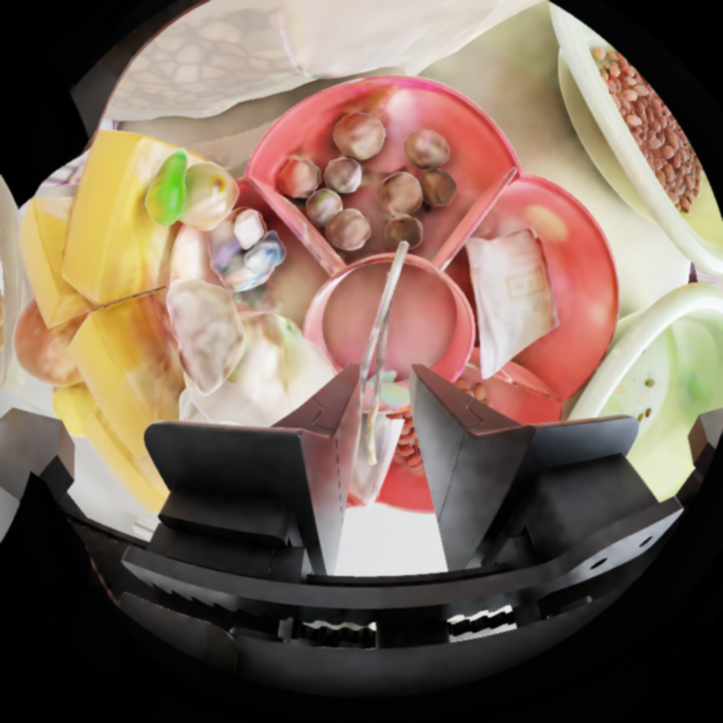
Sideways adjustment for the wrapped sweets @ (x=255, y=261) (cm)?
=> 6 cm left
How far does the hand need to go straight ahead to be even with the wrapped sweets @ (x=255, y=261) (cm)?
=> 5 cm
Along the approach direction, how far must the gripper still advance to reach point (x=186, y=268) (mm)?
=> 76 mm
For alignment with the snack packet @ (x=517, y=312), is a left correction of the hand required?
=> No
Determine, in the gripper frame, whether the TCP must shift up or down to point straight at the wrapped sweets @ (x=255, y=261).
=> Up
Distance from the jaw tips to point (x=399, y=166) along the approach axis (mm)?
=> 98 mm
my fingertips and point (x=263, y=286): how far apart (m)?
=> 0.13 m
